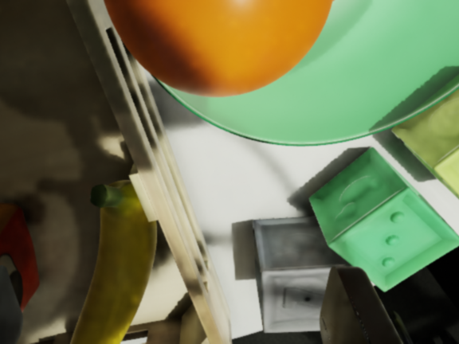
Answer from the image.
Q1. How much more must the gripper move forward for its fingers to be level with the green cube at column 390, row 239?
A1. 9.5 centimetres.

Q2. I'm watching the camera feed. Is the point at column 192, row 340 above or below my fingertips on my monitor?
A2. Below.

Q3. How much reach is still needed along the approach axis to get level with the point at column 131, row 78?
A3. 12.0 centimetres.

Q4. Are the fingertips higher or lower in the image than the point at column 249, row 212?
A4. Lower.

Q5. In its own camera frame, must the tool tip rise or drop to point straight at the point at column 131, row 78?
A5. Up.

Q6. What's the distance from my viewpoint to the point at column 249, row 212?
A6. 27.0 centimetres.

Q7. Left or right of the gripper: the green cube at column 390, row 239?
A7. Right.

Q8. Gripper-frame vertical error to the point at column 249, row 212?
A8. Down by 8.6 centimetres.

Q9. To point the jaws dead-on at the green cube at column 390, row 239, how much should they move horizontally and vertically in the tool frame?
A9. Right by 11.4 centimetres and down by 6.8 centimetres.

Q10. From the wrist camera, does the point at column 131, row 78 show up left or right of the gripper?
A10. Left.

